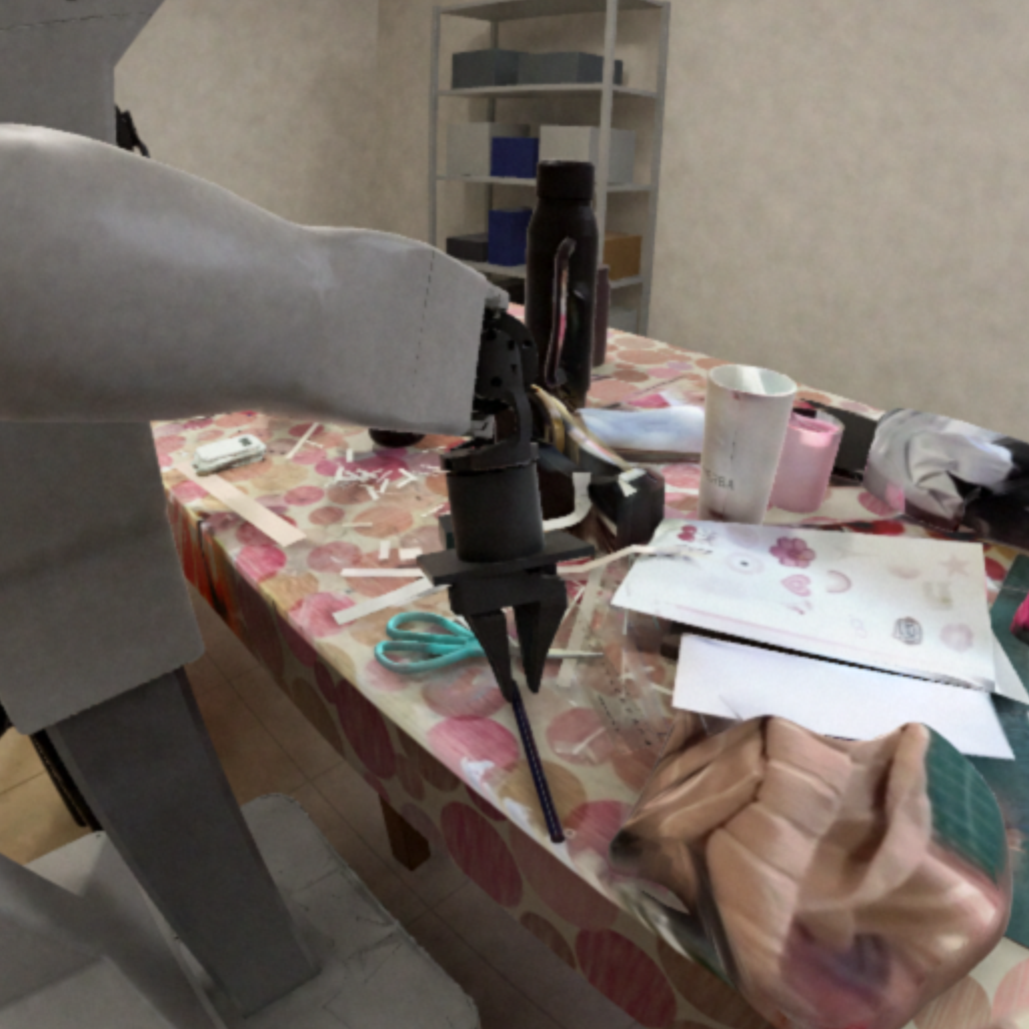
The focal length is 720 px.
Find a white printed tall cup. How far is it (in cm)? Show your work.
Location: (747, 415)
Endpoints: (702, 441), (782, 447)
Size in pixels = √((782 - 702)² + (447 - 441)²) = 80 px
Real size ≈ 7.5 cm
Depth = focal length × real size / size in pixels = 720 × 7.5 / 80 = 67.5 cm
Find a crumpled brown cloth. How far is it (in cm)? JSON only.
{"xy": [889, 903], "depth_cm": 28.8}
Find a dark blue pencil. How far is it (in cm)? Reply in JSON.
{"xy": [551, 817], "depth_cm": 38.3}
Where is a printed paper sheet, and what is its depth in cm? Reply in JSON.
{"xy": [929, 605], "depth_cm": 54.4}
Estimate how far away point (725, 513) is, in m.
0.672
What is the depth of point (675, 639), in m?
0.517
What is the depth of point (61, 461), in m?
0.330
